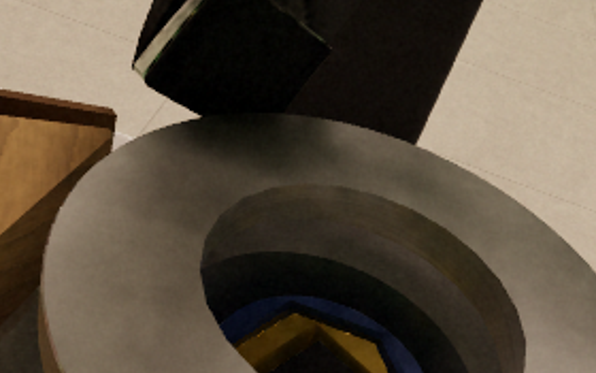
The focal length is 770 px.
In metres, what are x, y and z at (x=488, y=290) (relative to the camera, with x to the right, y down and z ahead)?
(0.028, 0.015, 0.112)

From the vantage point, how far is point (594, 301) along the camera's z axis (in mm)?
113

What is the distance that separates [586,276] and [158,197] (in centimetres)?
6.5

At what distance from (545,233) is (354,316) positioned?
33mm

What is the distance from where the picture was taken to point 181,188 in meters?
0.11

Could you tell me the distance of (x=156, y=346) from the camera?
83 millimetres

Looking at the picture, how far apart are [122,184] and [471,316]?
64 mm

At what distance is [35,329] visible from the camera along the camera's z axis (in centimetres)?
10.3

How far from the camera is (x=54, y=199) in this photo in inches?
4.67

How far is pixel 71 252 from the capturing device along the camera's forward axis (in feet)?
0.30

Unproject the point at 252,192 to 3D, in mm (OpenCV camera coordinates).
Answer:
(-7, 1, 110)

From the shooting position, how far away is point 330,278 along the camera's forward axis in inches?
5.31

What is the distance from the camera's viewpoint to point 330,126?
131mm

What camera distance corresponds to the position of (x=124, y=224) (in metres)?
0.10

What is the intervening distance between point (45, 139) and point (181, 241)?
0.04 metres

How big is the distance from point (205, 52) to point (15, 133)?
0.116 ft

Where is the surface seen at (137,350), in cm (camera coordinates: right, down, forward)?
(-1.8, 1.8, 8.2)
